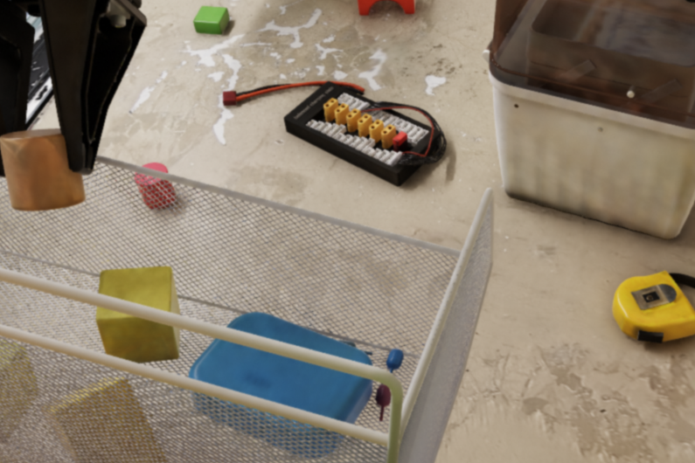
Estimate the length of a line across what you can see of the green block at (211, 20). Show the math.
Actual span ≈ 3.7 cm
Edge pixels: (194, 19), (228, 21)
Span in pixels = √((228 − 194)² + (21 − 19)²) = 34 px
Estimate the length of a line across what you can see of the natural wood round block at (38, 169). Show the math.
Actual span ≈ 2.5 cm
Edge pixels: (5, 176), (68, 164)
Span in pixels = √((68 − 5)² + (176 − 164)²) = 64 px
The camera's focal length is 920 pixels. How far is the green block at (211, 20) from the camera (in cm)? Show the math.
Distance from the camera = focal length × actual span ÷ span in pixels = 920 × 3.7 ÷ 34 = 100.1 cm
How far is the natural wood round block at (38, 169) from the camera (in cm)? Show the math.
Distance from the camera = focal length × actual span ÷ span in pixels = 920 × 2.5 ÷ 64 = 35.9 cm
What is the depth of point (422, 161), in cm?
81.6
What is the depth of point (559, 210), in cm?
80.1
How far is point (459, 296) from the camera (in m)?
0.313
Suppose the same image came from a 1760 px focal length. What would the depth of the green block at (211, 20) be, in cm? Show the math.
Distance from the camera = focal length × actual span ÷ span in pixels = 1760 × 3.7 ÷ 34 = 191.5 cm
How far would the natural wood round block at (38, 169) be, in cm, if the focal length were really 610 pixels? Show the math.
Distance from the camera = focal length × actual span ÷ span in pixels = 610 × 2.5 ÷ 64 = 23.8 cm
